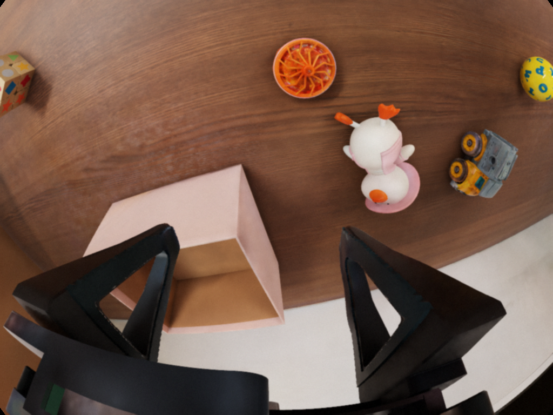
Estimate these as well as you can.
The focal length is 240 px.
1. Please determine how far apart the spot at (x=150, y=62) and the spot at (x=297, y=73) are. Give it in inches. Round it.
Around 5 in, point to point.
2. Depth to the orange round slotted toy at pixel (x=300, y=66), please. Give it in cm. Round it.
About 16 cm.
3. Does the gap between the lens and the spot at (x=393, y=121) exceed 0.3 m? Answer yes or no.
no
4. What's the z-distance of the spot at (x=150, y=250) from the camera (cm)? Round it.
Its depth is about 8 cm.
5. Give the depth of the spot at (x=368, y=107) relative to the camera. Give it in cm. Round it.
Estimated at 21 cm.
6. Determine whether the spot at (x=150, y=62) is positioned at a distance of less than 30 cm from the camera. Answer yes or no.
yes
